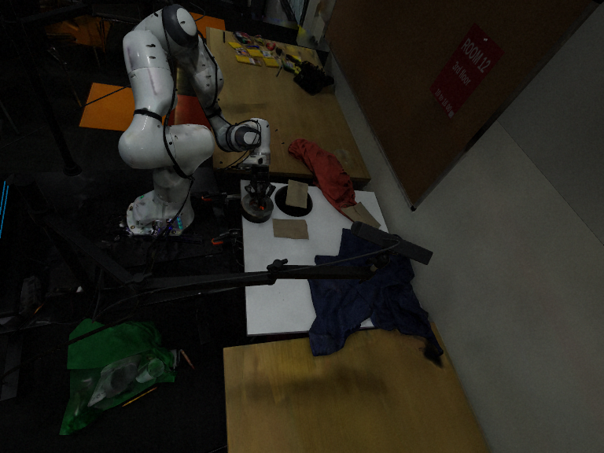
Say the depth of the red cloth at pixel (344, 189). Tell me briefly. Answer: The depth is 1671 mm.
How far back is the black tool pouch at pixel (311, 86) relative to the brown paper at pixel (295, 230), as seen by the camera? Tell me briefly. Answer: Just about 697 mm.
Distance between the black tool pouch at pixel (311, 86) and the spot at pixel (293, 224) please
Tell me briefly. Answer: ~1190 mm
